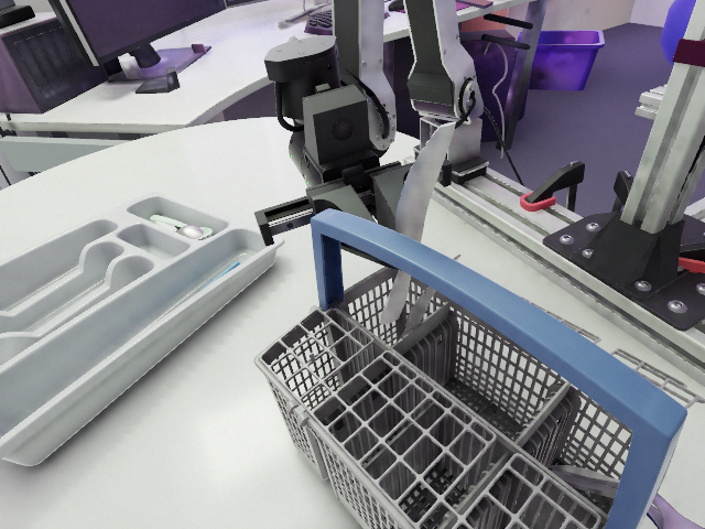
Work out how far pixel (126, 495) is from pixel (9, 49). (in inches) Roughly is fine. Spell it out.
forty-nine inches
Figure out whether the knife at pixel (435, 149) or the grey cutlery basket at pixel (413, 429) is nearer the camera.
the knife
Please compare pixel (517, 262) and pixel (320, 510) and say which is nearer to the camera.
pixel (320, 510)
i need the depth for pixel (604, 331)
(in inches) Roughly is fine. Spell it out.
seventeen inches
Depth of pixel (9, 49) from the viewer? (in inches) Roughly is fine. Spell it out.
forty-three inches
Which sits in front relative to the camera, pixel (77, 49) or pixel (285, 274)?
pixel (285, 274)
Pixel (126, 495) — depth? (in inches) Roughly is fine. Spell it out.
fourteen inches
How far apart are the grey cutlery basket at pixel (413, 429) and the knife at pixel (435, 149) in real space, point to point? (in inches) Roughly is fine. Spell it out.
seven inches
